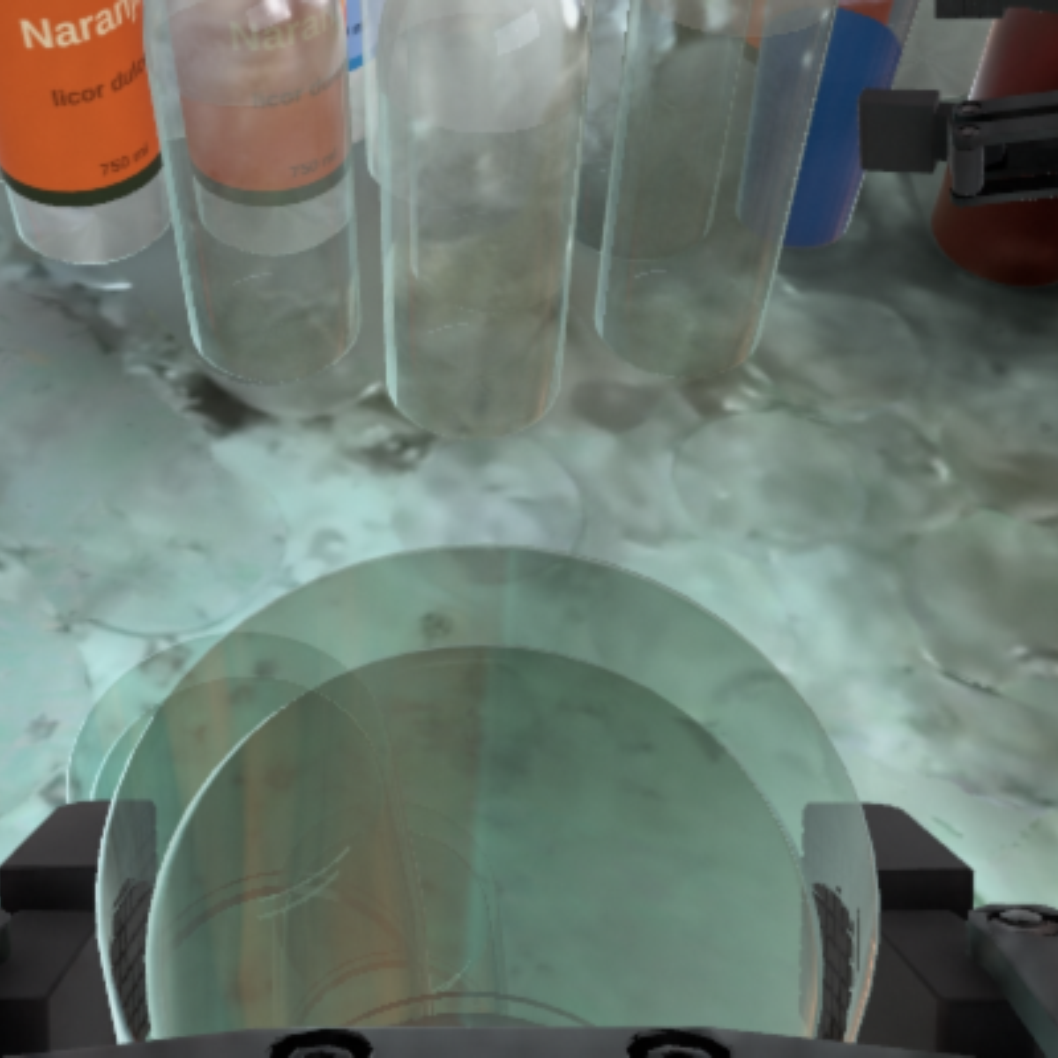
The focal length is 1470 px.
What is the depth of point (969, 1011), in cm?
8.8
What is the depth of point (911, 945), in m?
0.097
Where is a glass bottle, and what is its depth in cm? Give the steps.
Position in the image: (281, 194)
Edge pixels: (167, 192), (354, 183)
Apparent span = √((354 − 167)² + (192 − 183)²) = 187 px
True span ≈ 6.9 cm
Depth = focal length × true span / apparent span = 1470 × 6.9 / 187 = 54.2 cm
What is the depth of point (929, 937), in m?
0.098
